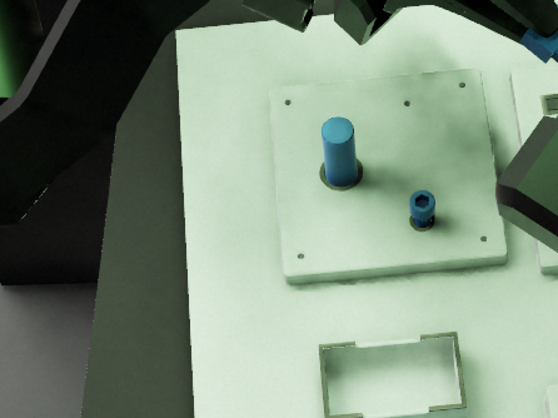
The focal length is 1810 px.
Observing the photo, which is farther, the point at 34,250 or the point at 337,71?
the point at 34,250

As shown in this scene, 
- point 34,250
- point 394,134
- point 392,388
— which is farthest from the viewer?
point 34,250

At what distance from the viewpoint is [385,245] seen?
0.892 meters

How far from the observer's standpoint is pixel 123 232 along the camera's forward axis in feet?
3.030

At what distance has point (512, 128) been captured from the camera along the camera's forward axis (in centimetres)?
92.9

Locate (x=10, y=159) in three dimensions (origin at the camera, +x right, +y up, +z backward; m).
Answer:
(-0.080, 0.015, -0.538)

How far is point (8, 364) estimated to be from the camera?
1.525 meters

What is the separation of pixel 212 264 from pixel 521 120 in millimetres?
173

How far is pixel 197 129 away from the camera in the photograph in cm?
94.3

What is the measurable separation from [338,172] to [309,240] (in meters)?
0.037

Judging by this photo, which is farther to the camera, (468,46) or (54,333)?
(54,333)

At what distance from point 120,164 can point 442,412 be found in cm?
22.3

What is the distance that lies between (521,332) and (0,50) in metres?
0.402

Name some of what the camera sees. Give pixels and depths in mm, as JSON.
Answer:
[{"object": "blue cylinder", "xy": [338, 159], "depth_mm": 888}, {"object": "small blue bolt", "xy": [421, 212], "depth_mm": 878}]

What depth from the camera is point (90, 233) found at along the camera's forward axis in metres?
1.477

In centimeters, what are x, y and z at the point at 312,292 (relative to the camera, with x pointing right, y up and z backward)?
(1.6, -4.1, -89.2)

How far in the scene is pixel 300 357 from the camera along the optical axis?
34.47 inches

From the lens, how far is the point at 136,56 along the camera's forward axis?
0.533 metres
